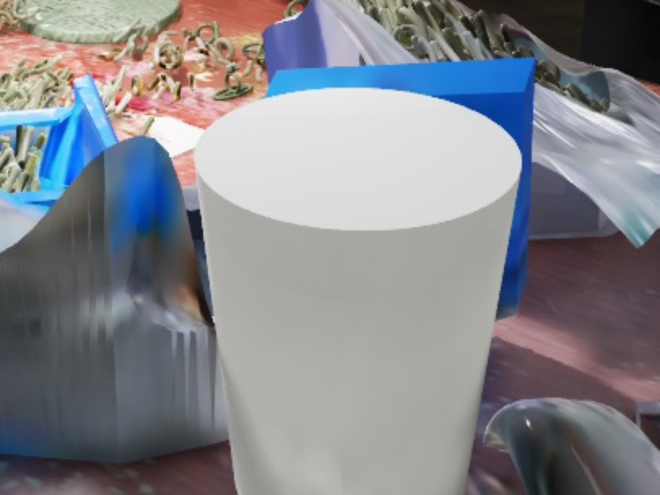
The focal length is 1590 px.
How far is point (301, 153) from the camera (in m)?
0.57
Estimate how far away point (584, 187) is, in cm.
72.0
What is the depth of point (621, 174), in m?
0.74
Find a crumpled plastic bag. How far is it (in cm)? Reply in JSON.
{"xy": [10, 289], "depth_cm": 59.6}
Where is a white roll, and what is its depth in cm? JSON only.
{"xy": [400, 289], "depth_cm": 53.5}
